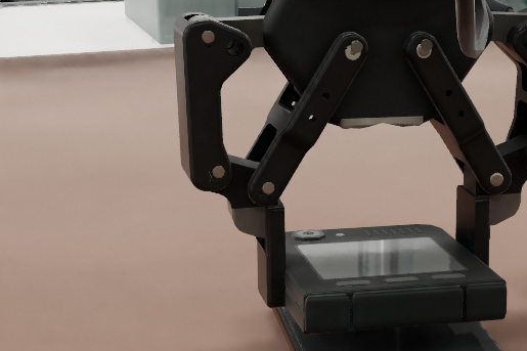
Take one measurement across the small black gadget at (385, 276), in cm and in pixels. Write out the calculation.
True size ≈ 7.4 cm
Edge pixels: (284, 284), (491, 268)
Size in pixels = √((491 - 284)² + (284 - 268)²) = 208 px
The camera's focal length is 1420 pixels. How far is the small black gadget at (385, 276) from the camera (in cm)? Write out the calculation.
Depth = focal length · true size / size in pixels = 1420 · 7.4 / 208 = 50.5 cm
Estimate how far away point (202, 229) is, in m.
0.71
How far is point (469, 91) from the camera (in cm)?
104.4
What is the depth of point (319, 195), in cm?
76.6
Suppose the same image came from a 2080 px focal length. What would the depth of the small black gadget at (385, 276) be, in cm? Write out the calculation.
Depth = focal length · true size / size in pixels = 2080 · 7.4 / 208 = 74.0 cm
